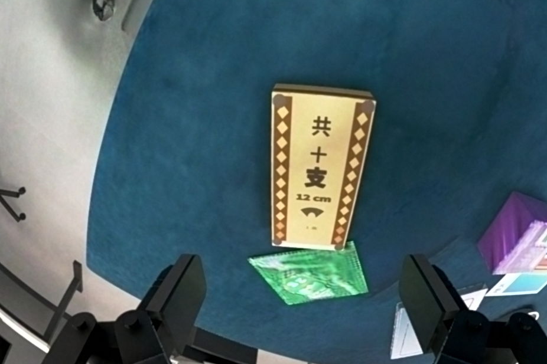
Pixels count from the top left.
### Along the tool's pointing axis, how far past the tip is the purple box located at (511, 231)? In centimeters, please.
6.5 cm.

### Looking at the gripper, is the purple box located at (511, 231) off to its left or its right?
Right.

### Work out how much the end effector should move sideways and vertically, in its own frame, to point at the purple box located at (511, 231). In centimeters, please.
Right by 17.9 cm, down by 2.7 cm.

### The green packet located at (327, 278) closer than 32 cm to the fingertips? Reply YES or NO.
YES.

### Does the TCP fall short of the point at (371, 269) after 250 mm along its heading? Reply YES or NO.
NO.

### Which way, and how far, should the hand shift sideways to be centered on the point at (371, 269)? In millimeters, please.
Right by 67 mm.

